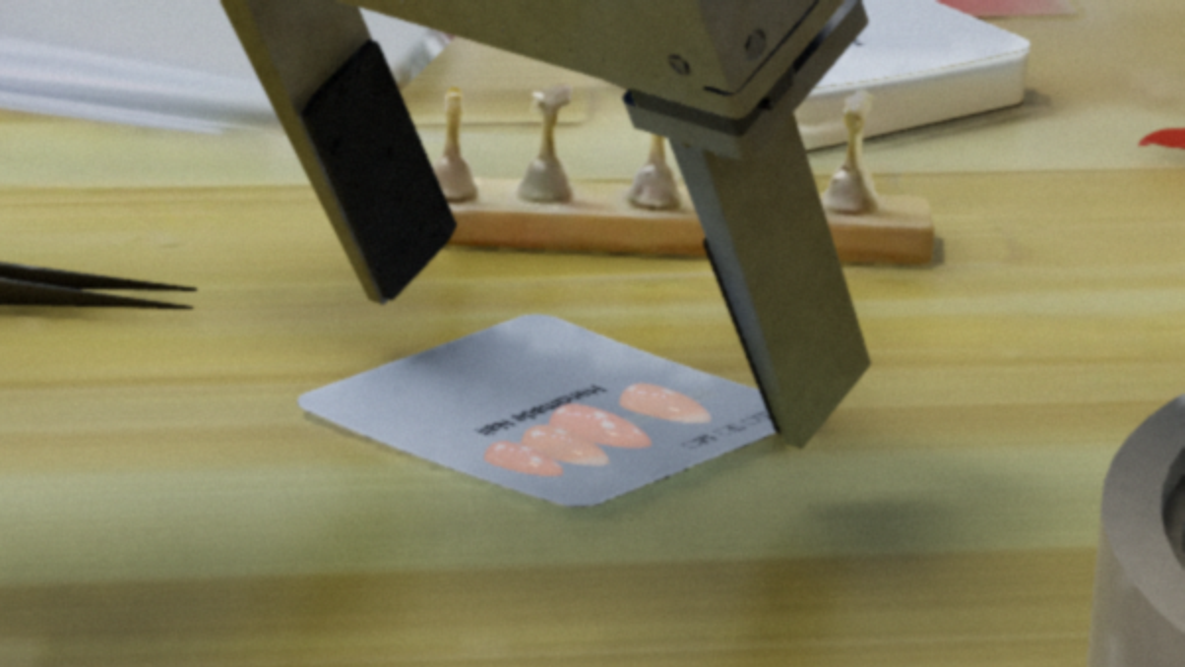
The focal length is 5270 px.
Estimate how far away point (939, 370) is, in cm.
104.3
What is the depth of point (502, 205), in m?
1.10
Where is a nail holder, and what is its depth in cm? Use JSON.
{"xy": [542, 174], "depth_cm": 109.8}
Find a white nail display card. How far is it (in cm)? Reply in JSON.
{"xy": [603, 433], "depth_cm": 99.4}
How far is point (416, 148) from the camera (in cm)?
102.5
